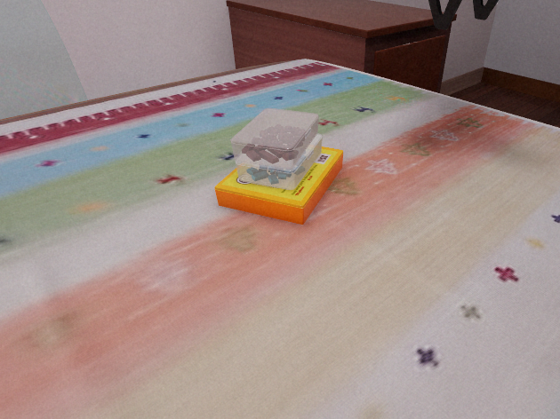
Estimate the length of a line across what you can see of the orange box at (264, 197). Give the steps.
Actual size ≈ 12.1 cm
Edges: (225, 207), (333, 180)
Size in the image = √((333 − 225)² + (207 − 180)²) = 111 px
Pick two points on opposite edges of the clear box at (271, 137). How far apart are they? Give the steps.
Actual size ≈ 7.6 cm
Edges: (237, 133), (310, 142)
Size in the image = √((310 − 237)² + (142 − 133)²) = 74 px
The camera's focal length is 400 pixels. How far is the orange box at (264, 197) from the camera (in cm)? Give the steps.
Distance = focal length × actual size ÷ size in the image = 400 × 12.1 ÷ 111 = 43.6 cm
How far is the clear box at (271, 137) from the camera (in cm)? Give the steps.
Distance = focal length × actual size ÷ size in the image = 400 × 7.6 ÷ 74 = 41.1 cm
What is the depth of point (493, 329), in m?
0.292
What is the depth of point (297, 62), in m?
0.878
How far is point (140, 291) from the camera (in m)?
0.314
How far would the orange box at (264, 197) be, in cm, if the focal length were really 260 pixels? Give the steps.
Distance = focal length × actual size ÷ size in the image = 260 × 12.1 ÷ 111 = 28.3 cm
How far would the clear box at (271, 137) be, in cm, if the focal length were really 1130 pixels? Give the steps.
Distance = focal length × actual size ÷ size in the image = 1130 × 7.6 ÷ 74 = 116.1 cm
